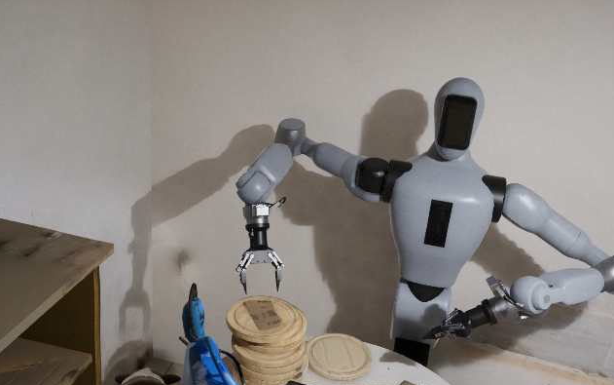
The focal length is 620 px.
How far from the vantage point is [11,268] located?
1.281 metres

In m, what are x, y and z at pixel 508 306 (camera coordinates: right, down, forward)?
(0.508, 0.287, 1.565)

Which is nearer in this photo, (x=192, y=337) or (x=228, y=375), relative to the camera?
(x=228, y=375)

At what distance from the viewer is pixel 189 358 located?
53.04 inches

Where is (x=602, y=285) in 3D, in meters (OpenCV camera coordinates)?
(0.800, 0.250, 1.676)

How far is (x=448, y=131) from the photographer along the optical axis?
169.0cm

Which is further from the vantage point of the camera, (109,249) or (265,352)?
(265,352)

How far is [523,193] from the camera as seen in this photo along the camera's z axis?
1738 mm

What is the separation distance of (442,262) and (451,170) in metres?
0.274

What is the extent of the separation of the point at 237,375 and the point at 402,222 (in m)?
0.631

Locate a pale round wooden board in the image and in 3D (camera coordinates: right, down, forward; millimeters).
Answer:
[324,354], at (52, 480, 1845)

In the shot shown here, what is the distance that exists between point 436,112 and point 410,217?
306 millimetres

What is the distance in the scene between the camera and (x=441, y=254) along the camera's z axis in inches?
71.11

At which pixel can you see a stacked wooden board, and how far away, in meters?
(237, 320), 1.701 meters

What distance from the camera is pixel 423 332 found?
207.3 cm

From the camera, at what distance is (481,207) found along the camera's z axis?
5.681 feet

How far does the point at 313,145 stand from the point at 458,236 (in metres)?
0.548

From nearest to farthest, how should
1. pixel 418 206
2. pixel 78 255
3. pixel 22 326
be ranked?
1. pixel 22 326
2. pixel 78 255
3. pixel 418 206

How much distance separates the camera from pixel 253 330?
166.3cm
